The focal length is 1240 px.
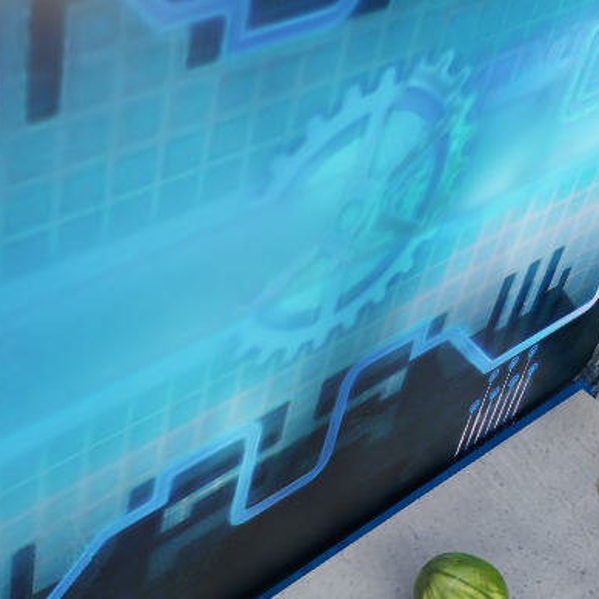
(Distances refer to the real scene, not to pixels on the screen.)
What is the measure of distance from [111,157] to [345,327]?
38.6 cm

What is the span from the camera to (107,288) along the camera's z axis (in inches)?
31.26

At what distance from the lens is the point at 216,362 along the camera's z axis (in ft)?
3.102

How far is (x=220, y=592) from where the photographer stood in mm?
1214

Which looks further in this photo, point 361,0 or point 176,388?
point 176,388

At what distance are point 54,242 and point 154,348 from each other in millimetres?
163

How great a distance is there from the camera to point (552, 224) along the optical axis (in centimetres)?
125.6

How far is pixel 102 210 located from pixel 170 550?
431 mm

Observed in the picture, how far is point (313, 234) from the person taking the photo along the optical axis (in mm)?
935

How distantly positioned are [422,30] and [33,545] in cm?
46.6

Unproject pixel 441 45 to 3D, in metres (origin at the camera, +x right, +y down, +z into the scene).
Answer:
(0.103, -0.184, 0.904)

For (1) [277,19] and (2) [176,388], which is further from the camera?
(2) [176,388]

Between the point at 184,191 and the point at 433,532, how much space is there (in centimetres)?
70.6

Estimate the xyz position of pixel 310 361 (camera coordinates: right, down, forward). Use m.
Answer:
(0.009, 0.052, 1.055)

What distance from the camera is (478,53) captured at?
0.948m

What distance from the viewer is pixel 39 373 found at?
797mm

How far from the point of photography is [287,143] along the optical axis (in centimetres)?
84.0

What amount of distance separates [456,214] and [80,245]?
43.3 centimetres

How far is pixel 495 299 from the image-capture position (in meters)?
1.267

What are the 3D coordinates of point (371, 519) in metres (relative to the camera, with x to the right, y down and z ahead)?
(0.082, 0.248, 1.397)
